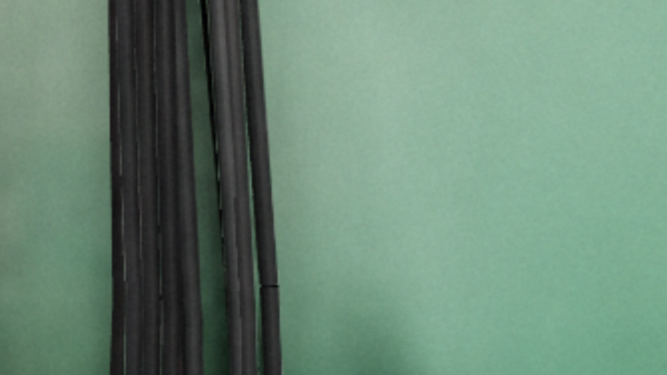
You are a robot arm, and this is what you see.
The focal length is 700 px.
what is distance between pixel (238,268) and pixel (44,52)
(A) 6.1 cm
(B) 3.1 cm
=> (A)
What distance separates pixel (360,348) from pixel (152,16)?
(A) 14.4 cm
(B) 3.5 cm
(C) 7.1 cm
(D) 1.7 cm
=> (C)
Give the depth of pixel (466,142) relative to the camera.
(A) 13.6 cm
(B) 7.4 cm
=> (A)
